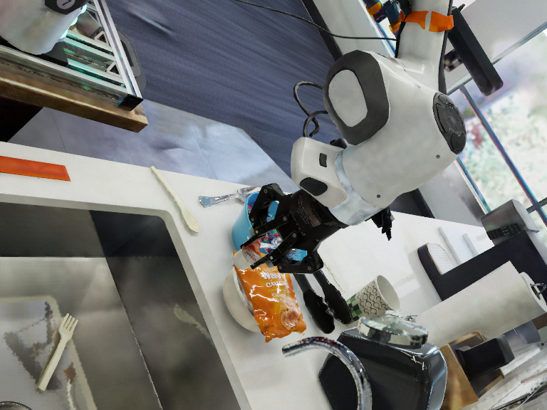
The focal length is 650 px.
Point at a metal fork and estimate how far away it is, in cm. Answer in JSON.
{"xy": [206, 199], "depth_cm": 121.2}
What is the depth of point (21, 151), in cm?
89.8
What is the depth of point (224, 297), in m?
1.07
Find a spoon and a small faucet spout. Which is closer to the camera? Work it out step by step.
Spoon: at (192, 226), depth: about 112.9 cm
Small faucet spout: at (340, 350), depth: about 83.0 cm
Comparison: 83.0 < 112.9
Closer to the camera: small faucet spout
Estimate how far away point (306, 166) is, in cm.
75.4
